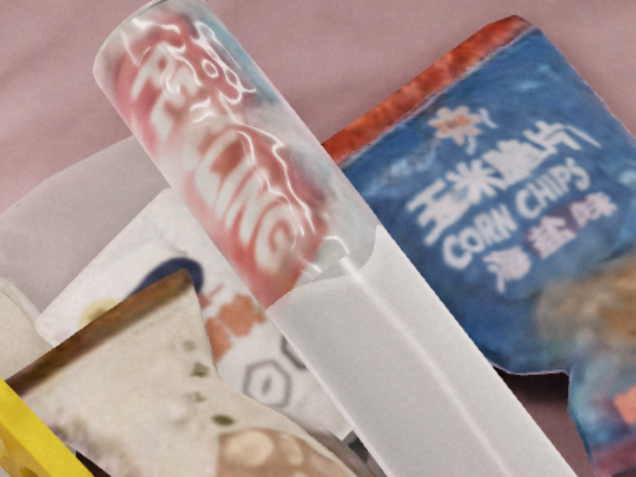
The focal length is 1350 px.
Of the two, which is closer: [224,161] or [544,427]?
[224,161]

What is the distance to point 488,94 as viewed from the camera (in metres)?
0.482

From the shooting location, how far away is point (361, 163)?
18.38 inches

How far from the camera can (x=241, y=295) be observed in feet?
1.480

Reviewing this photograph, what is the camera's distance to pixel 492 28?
511 mm

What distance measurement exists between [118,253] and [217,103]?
0.223ft

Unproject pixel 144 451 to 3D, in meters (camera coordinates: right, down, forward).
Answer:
(-0.051, 0.062, 0.392)

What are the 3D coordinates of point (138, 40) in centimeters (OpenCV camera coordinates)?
(-5.7, -6.3, 43.0)

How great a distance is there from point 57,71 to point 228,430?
0.174 meters

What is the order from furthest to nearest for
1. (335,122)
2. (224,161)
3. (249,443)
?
(335,122)
(224,161)
(249,443)

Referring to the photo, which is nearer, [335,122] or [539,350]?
[539,350]

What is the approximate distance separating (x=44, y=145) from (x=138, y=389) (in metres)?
0.122

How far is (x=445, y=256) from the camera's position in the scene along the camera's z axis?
44.7 cm

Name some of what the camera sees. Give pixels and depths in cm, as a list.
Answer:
- plastic wrap roll (331,315): 40.5 cm

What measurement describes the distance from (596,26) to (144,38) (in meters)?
0.183

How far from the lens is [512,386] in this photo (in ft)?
1.501

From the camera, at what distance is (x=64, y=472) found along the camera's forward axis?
0.392 metres

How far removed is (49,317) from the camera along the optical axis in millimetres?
445
